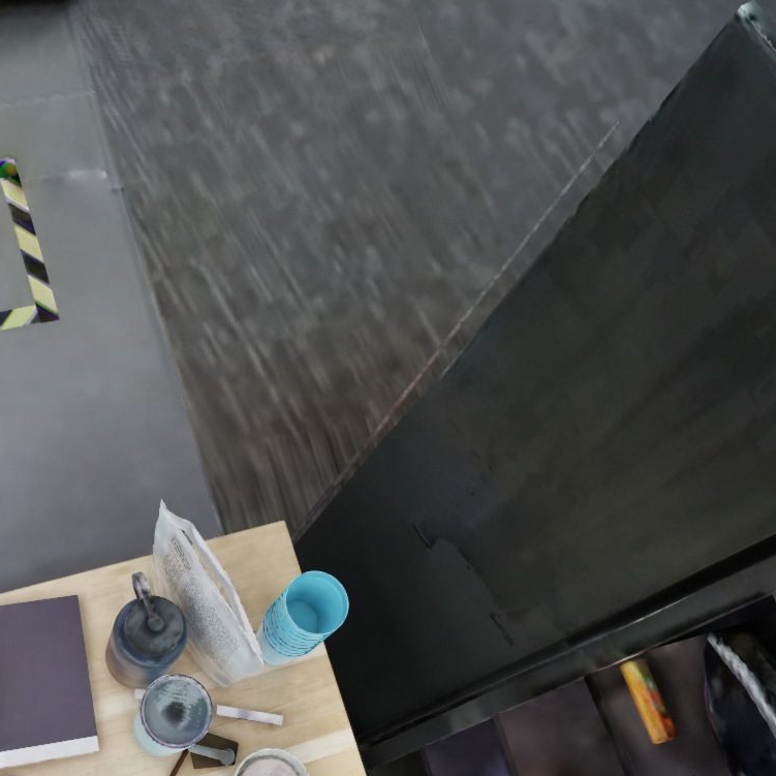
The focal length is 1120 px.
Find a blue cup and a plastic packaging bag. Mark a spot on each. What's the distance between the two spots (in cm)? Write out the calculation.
Blue cup: at (320, 600), depth ≈ 139.9 cm
Plastic packaging bag: at (209, 634), depth ≈ 139.4 cm
Difference across the image ≈ 14.6 cm
Depth difference = 139.9 - 139.4 = 0.5 cm
Total distance = √(difference across the image² + depth difference²) = √(14.6² + 0.5²) = 14.6 cm
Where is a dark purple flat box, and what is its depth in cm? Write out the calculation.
Position in the image: (50, 652)
Opposite edges: (19, 602), (41, 761)
Size in pixels = √((41 - 19)² + (761 - 602)²) = 161 px
Real size ≈ 21.0 cm
Distance from the camera = focal length · real size / size in pixels = 1120 · 21.0 / 161 = 146.1 cm
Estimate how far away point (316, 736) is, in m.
1.52
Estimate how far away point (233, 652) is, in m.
1.35
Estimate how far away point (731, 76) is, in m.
0.90
